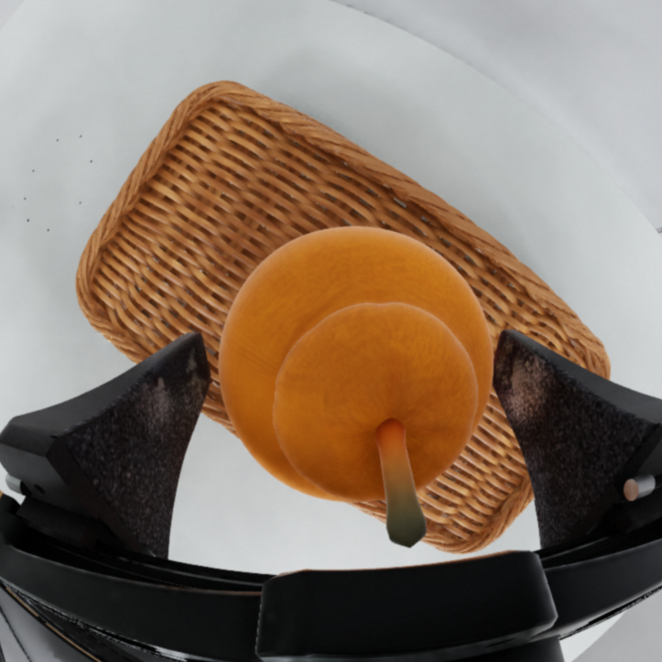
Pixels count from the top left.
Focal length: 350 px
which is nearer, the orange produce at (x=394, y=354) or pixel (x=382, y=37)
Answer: The orange produce at (x=394, y=354)
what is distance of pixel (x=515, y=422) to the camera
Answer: About 9.7 centimeters
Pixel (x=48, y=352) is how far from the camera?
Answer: About 22.3 centimeters
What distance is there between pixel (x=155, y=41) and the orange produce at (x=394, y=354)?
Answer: About 32.9 centimeters
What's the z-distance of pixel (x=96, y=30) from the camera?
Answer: About 19.3 centimeters
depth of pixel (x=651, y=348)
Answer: About 21.5 centimeters
